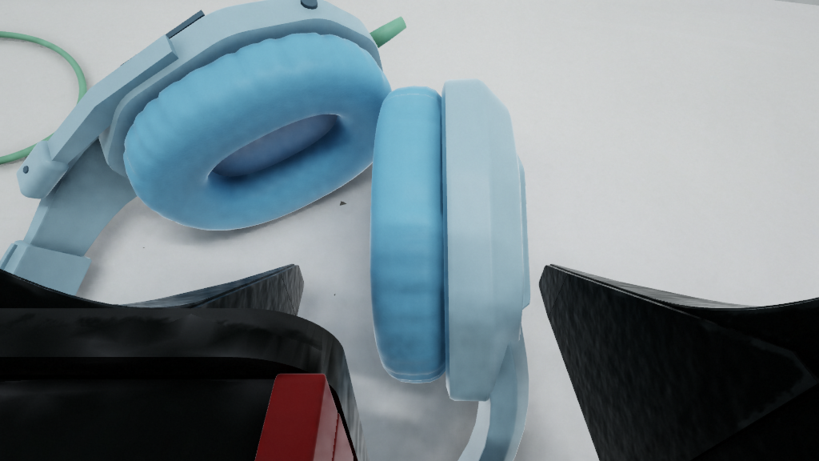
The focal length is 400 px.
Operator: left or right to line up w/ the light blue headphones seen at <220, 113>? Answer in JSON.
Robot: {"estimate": "left"}
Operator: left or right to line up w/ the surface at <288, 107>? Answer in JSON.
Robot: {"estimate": "left"}
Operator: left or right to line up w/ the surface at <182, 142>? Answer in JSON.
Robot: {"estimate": "left"}
